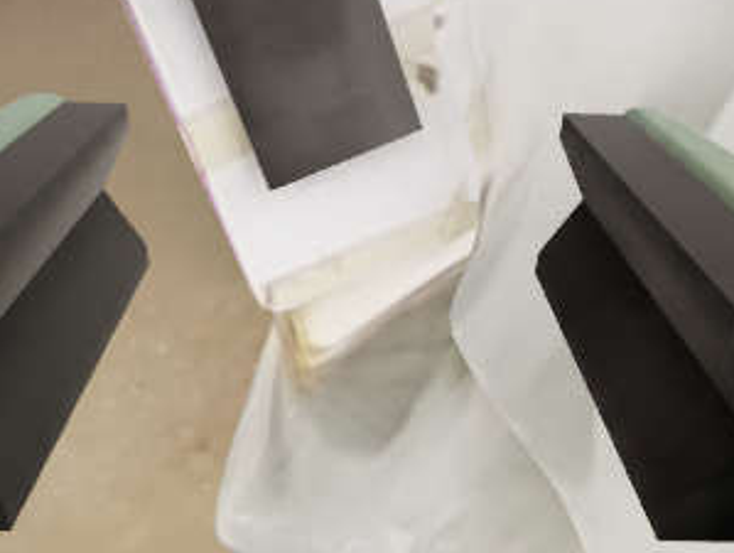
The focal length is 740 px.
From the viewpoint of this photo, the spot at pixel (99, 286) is 0.084 m away.
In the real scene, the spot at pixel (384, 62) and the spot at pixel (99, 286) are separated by 0.109 m, point to point.
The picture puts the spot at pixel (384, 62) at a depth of 0.175 m.
